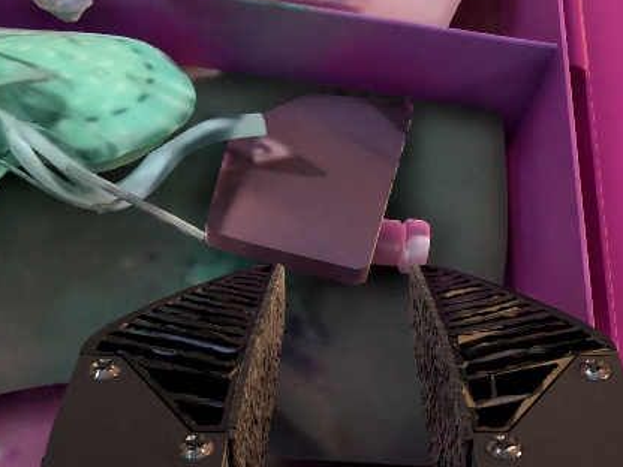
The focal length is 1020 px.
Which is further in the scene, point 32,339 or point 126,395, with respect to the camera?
point 32,339

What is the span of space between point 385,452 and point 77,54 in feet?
0.37

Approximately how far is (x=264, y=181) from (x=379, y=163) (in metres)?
0.03

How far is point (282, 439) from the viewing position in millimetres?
227

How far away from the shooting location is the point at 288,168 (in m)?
0.24

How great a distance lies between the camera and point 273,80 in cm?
27.1

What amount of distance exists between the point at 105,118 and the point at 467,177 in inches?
3.69

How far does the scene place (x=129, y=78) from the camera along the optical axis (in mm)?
226

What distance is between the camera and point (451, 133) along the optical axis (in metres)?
0.27

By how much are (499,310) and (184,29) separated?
126 mm

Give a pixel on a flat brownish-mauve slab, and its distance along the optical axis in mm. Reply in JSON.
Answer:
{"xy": [325, 211], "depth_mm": 225}

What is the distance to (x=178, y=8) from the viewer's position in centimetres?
25.3

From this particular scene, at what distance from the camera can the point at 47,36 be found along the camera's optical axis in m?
0.24

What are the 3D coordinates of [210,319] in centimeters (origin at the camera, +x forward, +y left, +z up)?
(16.8, 1.6, -1.4)

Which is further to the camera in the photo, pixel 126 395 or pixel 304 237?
pixel 304 237

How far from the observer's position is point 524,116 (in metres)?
0.28

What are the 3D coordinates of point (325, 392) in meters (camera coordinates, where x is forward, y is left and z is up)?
(0.228, -0.003, -0.035)
